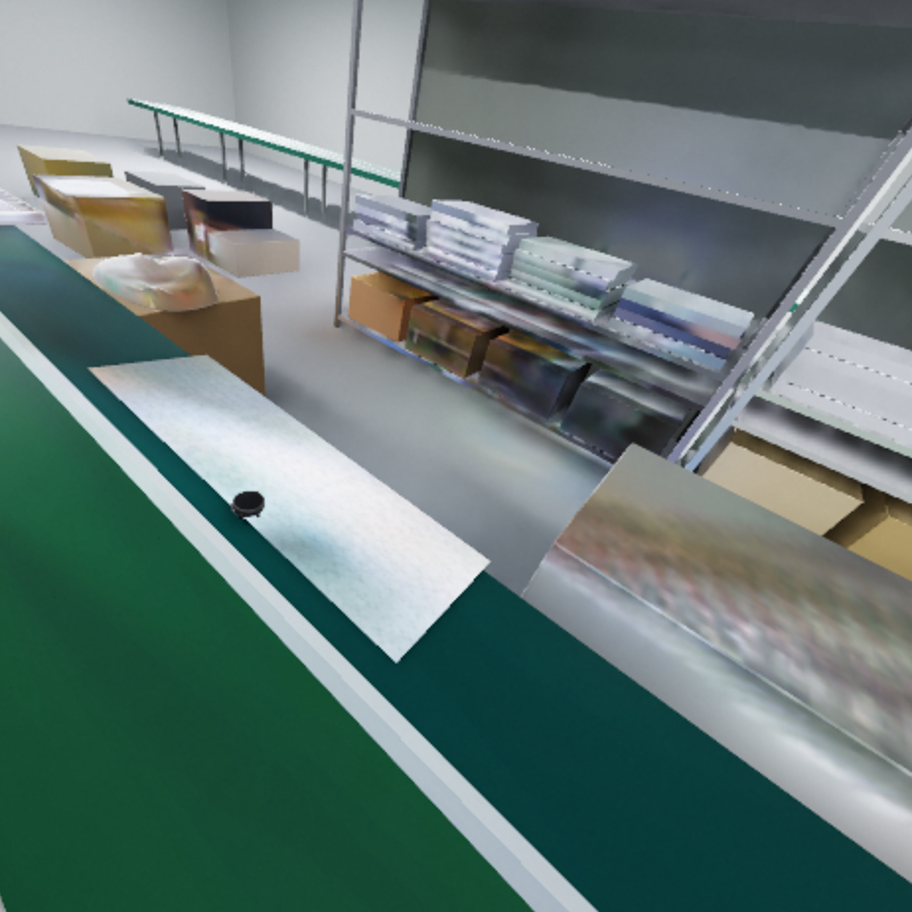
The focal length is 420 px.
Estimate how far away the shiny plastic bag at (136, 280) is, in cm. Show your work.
Real span ≈ 40.6 cm
Edge pixels: (92, 277), (214, 287)
Apparent span = √((214 - 92)² + (287 - 277)²) = 122 px
Depth = focal length × real span / apparent span = 420 × 40.6 / 122 = 139.8 cm
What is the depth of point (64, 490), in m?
0.586
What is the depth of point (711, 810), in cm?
41.5
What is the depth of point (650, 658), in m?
0.642
